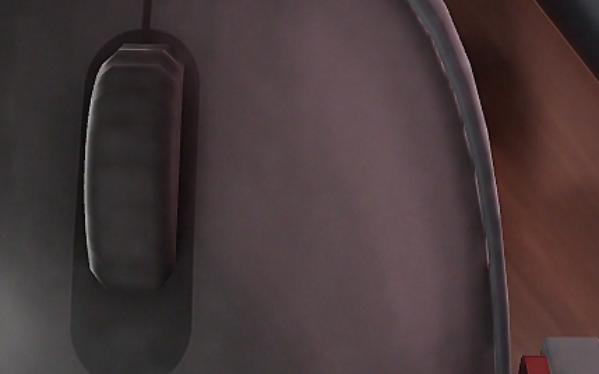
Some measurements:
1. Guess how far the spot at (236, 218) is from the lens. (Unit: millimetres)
73 mm, roughly.
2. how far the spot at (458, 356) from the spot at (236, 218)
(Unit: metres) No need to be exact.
Just about 0.02 m.
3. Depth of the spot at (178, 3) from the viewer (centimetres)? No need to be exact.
Somewhere near 8 cm.
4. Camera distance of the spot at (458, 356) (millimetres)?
Somewhere near 77 mm.
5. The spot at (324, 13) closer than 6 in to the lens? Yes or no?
yes
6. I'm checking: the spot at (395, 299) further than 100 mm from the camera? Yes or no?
no
